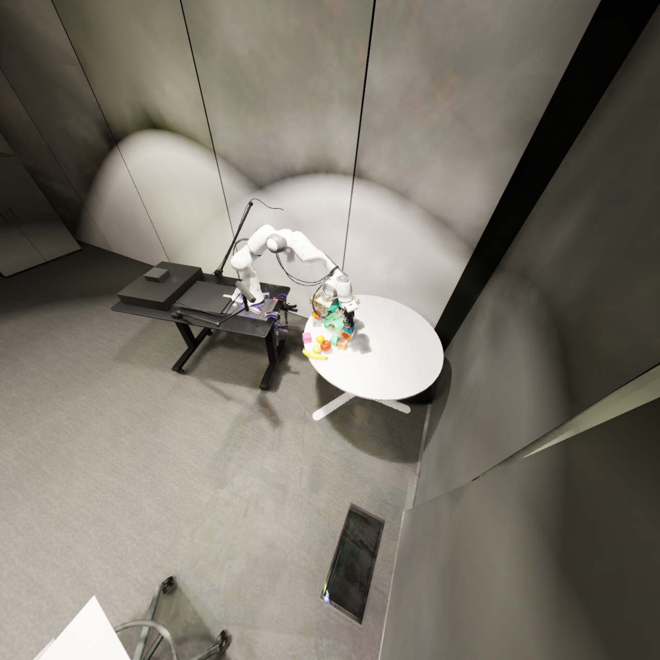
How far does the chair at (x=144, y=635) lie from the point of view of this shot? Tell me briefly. 1.13 m from the camera.
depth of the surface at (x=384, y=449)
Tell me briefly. Somewhere near 1.92 m.
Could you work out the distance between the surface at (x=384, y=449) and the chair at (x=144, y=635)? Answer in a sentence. It comes to 1.59 m.
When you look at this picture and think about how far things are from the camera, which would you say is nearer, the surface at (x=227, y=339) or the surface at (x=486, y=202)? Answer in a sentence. The surface at (x=486, y=202) is closest.
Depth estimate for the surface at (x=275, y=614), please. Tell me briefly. Approximately 1.29 m.
